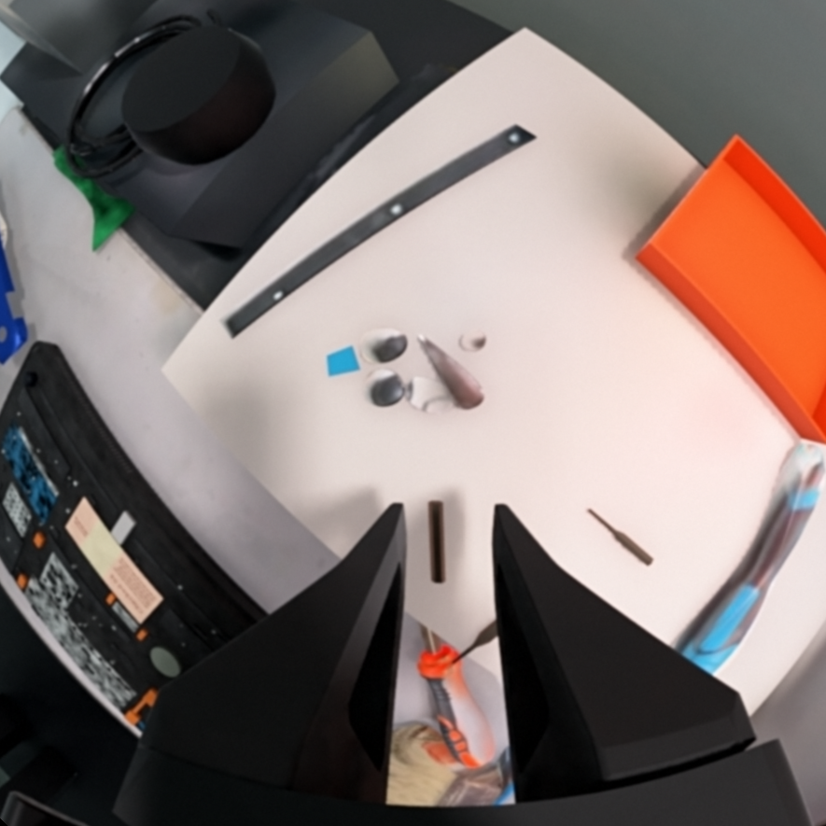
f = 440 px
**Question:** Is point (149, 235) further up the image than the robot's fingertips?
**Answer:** Yes.

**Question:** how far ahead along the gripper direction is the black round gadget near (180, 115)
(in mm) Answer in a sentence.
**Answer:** The approach depth from the fingertips to the black round gadget near (180, 115) is about 69 mm.

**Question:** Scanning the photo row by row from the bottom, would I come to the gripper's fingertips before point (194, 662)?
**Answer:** No.

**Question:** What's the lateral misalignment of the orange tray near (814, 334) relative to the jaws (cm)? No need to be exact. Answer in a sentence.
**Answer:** The off-center distance of the orange tray near (814, 334) from the gripper centerline is 15 cm right.

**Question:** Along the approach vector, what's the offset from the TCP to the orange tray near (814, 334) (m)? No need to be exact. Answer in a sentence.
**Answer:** Along the gripper's pointing direction, the orange tray near (814, 334) lies ahead of the fingertips by 0.05 m.

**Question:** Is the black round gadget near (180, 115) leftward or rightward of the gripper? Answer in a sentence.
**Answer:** With respect to the fingers, the black round gadget near (180, 115) is located on the left.

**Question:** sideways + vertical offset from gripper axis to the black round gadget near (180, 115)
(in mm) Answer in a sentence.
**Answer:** The alignment correction needed for the black round gadget near (180, 115) in the end effector's frame is 98 mm left and 113 mm up.

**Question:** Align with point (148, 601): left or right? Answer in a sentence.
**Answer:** Measured against the claw, point (148, 601) lies left.

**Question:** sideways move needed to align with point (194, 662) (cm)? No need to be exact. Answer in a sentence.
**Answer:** The TCP must translate sideways to align with point (194, 662), by 14 cm left.

